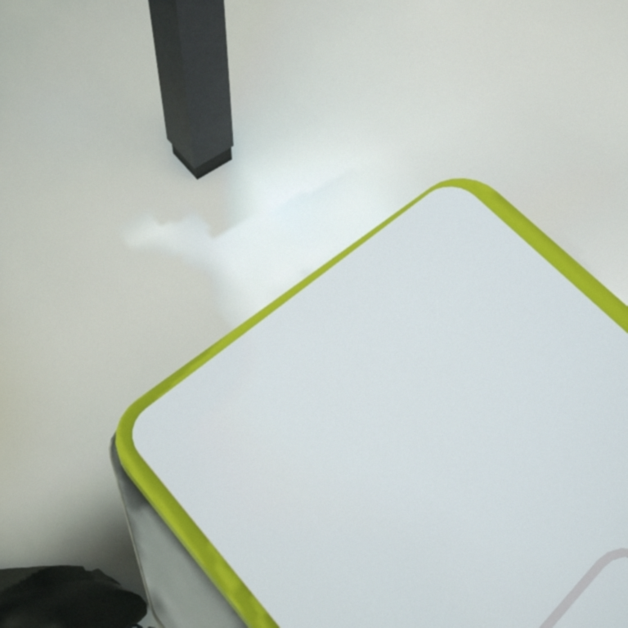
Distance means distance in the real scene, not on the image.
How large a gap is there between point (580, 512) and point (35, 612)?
393mm

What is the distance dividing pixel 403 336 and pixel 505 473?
104mm

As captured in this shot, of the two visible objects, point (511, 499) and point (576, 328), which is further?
point (576, 328)

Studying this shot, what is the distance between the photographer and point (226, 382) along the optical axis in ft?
2.376

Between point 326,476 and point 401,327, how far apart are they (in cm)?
10.7

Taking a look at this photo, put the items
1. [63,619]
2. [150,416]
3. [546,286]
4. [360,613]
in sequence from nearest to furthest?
1. [360,613]
2. [150,416]
3. [546,286]
4. [63,619]

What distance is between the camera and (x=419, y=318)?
2.450 feet

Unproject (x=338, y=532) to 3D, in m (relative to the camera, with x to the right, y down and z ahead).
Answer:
(0.013, 0.119, 0.676)

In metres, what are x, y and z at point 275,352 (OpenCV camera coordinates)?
(-0.022, 0.022, 0.735)

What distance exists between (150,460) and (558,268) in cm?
27.6

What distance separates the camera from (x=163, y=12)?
940 mm

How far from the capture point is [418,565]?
2.185ft

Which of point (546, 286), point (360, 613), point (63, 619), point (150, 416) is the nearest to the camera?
point (360, 613)

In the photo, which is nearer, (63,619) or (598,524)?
(598,524)

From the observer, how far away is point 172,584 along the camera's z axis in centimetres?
67.6

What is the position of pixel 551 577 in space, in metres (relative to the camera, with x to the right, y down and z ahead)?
(0.127, 0.140, 0.662)

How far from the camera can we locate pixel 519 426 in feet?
2.326

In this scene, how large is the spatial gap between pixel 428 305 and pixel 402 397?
6.5cm

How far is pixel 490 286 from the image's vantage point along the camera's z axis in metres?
0.759

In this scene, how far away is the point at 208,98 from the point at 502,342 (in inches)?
15.44

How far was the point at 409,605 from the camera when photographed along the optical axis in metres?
0.654

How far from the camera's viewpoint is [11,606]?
2.859 ft

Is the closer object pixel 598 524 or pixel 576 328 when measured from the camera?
pixel 598 524
